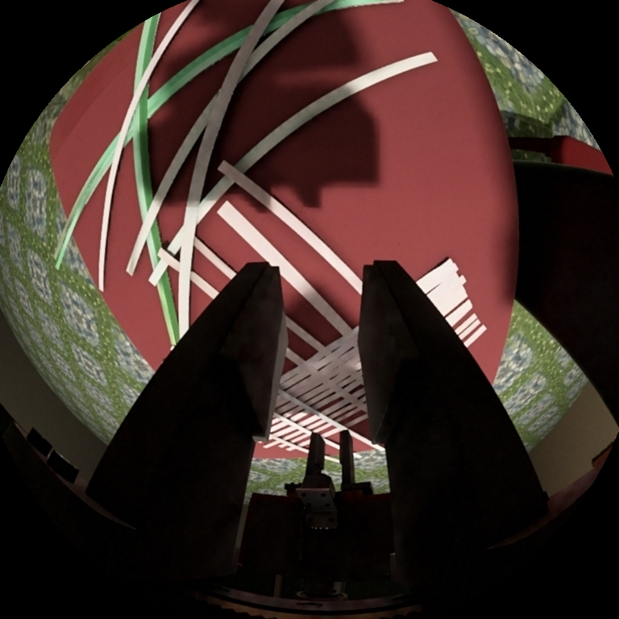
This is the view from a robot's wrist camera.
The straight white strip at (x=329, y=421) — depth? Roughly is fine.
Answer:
27 centimeters
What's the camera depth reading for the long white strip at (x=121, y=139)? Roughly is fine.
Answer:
11 centimeters
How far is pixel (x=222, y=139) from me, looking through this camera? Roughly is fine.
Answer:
12 centimeters
